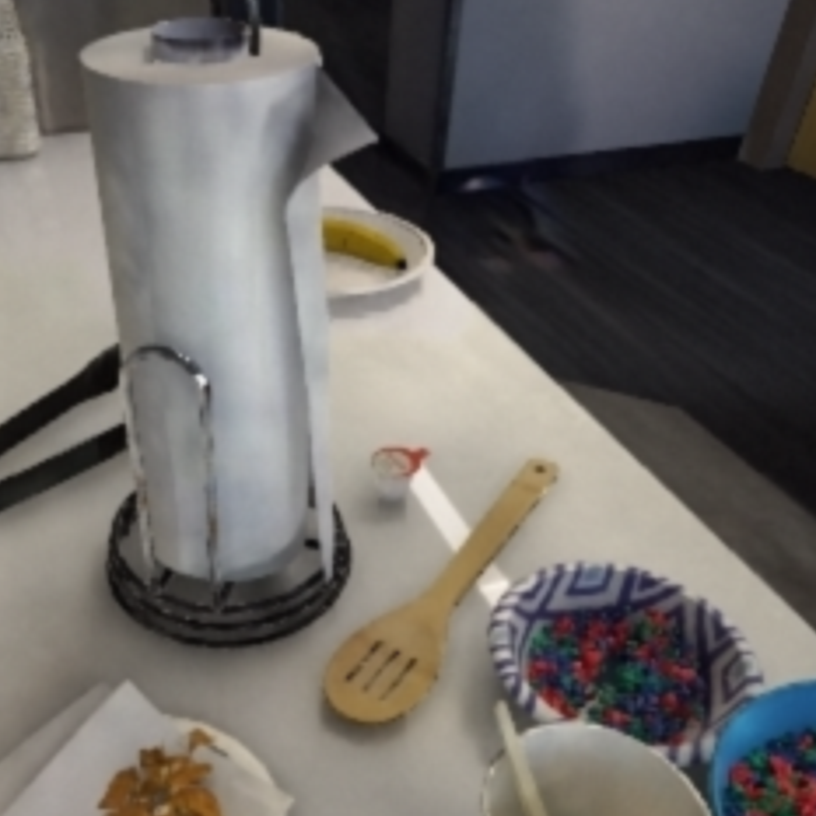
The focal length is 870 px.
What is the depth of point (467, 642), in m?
0.551
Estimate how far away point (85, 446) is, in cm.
66.1
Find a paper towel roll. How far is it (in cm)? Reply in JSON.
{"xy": [222, 260], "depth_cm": 40.0}
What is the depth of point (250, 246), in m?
0.400
